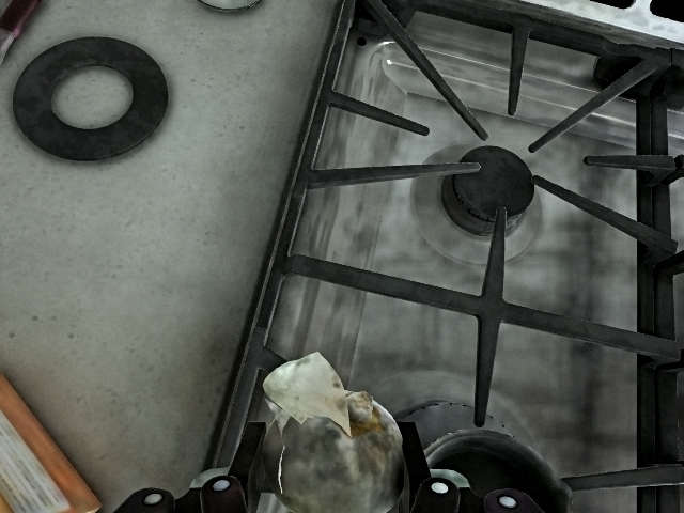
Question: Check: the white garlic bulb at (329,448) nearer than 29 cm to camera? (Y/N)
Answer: Y

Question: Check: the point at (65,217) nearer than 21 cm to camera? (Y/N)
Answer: N

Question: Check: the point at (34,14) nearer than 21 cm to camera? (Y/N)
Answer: N

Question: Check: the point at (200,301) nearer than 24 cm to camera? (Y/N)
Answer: N

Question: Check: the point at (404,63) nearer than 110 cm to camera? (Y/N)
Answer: Y

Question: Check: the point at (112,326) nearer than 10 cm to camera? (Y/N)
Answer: N

